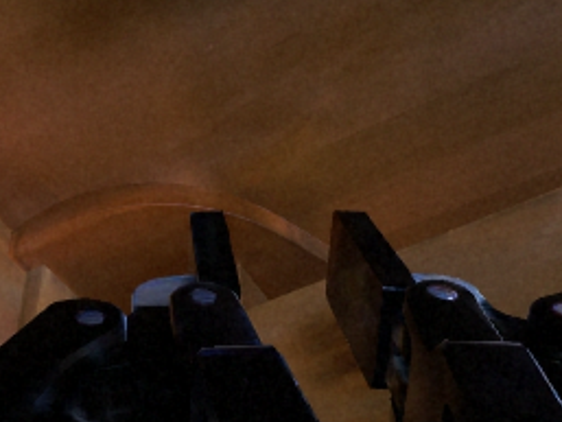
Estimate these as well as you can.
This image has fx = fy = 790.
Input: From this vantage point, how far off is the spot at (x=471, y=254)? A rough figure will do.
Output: ~26 cm
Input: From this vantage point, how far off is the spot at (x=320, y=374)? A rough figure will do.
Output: ~25 cm
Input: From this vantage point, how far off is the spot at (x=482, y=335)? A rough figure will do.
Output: ~12 cm
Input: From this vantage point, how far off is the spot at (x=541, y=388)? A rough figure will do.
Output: ~10 cm
